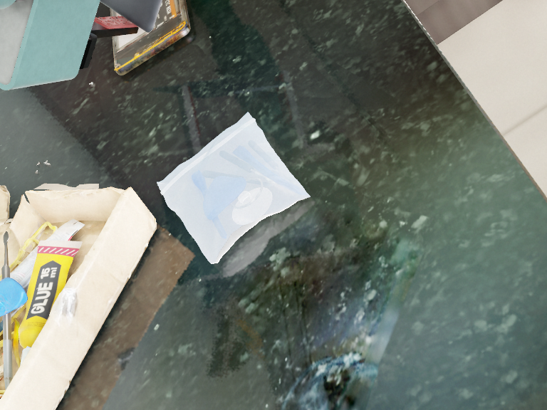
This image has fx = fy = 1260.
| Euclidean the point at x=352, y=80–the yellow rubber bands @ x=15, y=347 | 28.2 centimetres |
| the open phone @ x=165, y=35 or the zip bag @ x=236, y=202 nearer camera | The zip bag |
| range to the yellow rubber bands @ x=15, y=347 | 82.5 centimetres |
